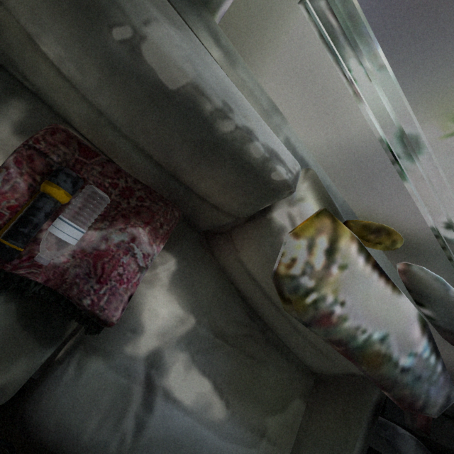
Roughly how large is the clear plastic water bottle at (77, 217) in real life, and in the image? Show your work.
Real span: about 18.4 cm
Edge pixels: (43, 257), (101, 190)
Apparent span = sqrt((101 - 43)^2 + (257 - 190)^2) = 89 px
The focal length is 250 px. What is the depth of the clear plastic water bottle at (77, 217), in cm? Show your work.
Distance = focal length * real span / apparent span = 250 * 18.4 / 89 = 51.7 cm
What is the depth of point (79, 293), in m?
0.533
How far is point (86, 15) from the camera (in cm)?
45.6
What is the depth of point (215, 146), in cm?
55.6
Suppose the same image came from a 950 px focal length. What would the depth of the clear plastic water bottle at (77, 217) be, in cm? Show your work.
Distance = focal length * real span / apparent span = 950 * 18.4 / 89 = 196.4 cm
